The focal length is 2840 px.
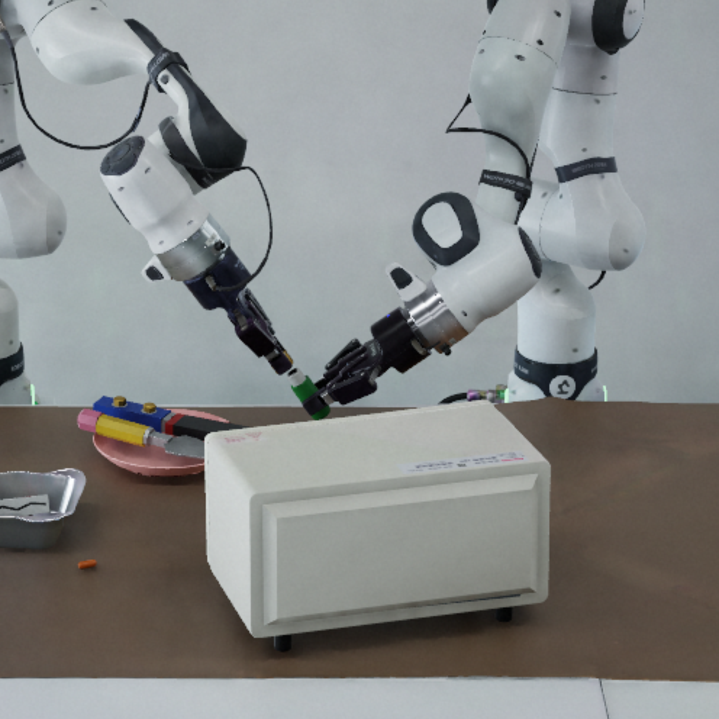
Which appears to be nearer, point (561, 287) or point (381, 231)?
point (561, 287)

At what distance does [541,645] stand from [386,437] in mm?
305

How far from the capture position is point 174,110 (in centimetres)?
442.0

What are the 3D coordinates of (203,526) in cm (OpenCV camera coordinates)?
(-19.7, 21.2, 359.3)

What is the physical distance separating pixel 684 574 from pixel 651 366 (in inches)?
45.45

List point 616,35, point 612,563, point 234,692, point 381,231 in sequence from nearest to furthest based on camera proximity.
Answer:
1. point 234,692
2. point 612,563
3. point 616,35
4. point 381,231

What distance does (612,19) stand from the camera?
378.2cm

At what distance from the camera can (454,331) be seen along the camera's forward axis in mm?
3628

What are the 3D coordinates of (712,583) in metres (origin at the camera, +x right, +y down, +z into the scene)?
(0.429, 0.272, 3.455)

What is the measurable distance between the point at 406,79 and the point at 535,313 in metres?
0.568

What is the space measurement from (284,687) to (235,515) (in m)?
0.206

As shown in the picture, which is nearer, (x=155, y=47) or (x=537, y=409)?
(x=155, y=47)

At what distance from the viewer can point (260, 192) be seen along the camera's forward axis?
14.674 ft

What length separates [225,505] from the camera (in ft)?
10.805

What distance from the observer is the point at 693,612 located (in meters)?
3.383

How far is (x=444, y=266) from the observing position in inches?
143.14

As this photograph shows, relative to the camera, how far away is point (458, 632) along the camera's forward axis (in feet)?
10.911
